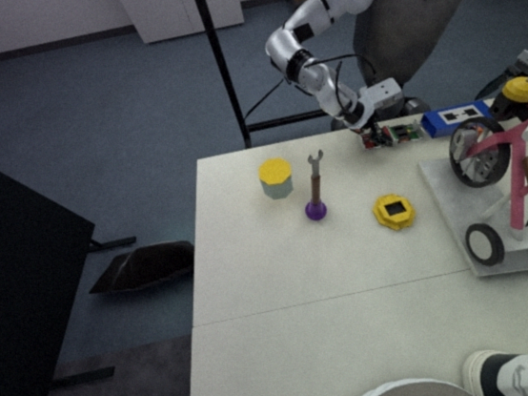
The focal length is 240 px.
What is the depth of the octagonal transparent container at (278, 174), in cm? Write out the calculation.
Actual span ~ 9.0 cm
Edges: (273, 158), (278, 199)
Span in pixels = sqrt((278 - 273)**2 + (199 - 158)**2) = 41 px
Distance = focal length * actual span / span in pixels = 240 * 9.0 / 41 = 52.7 cm
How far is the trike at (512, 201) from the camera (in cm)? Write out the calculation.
Actual span ~ 24.3 cm
Edges: (503, 126), (522, 270)
Span in pixels = sqrt((522 - 503)**2 + (270 - 126)**2) = 145 px
Distance = focal length * actual span / span in pixels = 240 * 24.3 / 145 = 40.2 cm
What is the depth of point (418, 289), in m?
0.415
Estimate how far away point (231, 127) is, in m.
1.926
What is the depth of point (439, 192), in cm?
49.5
